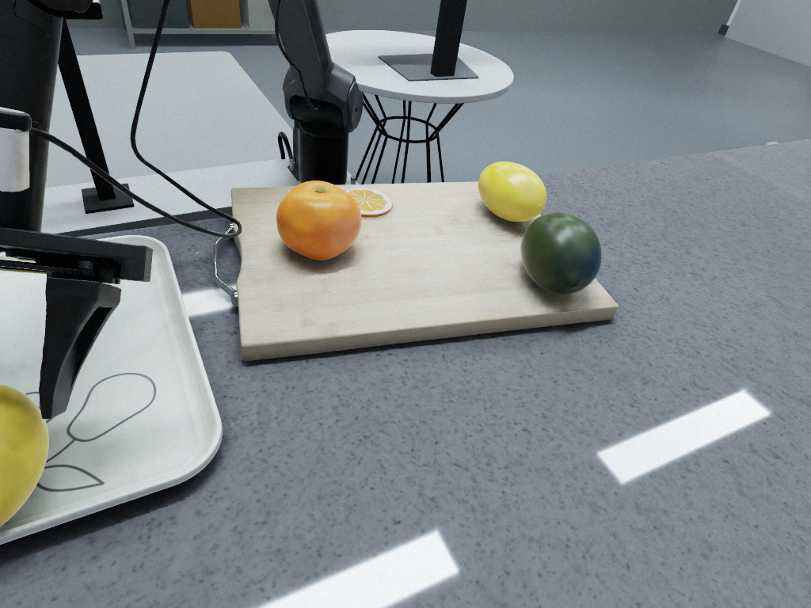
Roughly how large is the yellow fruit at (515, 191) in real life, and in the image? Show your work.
Actual span: about 6.8 cm
Endpoints: (479, 191), (546, 191)
Apparent span = 546 - 479 = 67 px
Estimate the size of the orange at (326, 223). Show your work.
Actual span: about 7.0 cm
Endpoints: (281, 201), (356, 238)
Apparent span = sqrt((356 - 281)^2 + (238 - 201)^2) = 84 px
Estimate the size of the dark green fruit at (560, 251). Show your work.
Actual span: about 7.4 cm
Endpoints: (531, 222), (591, 282)
Apparent span = sqrt((591 - 531)^2 + (282 - 222)^2) = 85 px
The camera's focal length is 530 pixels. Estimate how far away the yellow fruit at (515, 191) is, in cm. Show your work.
Distance = focal length * actual span / apparent span = 530 * 6.8 / 67 = 53.8 cm
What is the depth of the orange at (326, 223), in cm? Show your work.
Distance = focal length * actual span / apparent span = 530 * 7.0 / 84 = 44.2 cm
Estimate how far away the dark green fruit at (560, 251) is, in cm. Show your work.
Distance = focal length * actual span / apparent span = 530 * 7.4 / 85 = 46.1 cm
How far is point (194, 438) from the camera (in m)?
0.331
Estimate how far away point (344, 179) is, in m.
0.806
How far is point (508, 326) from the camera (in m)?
0.445
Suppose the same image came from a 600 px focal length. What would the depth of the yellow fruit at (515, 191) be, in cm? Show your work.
Distance = focal length * actual span / apparent span = 600 * 6.8 / 67 = 60.9 cm
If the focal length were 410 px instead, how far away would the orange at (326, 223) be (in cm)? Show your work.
Distance = focal length * actual span / apparent span = 410 * 7.0 / 84 = 34.2 cm
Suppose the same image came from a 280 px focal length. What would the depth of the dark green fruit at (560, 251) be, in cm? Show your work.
Distance = focal length * actual span / apparent span = 280 * 7.4 / 85 = 24.4 cm
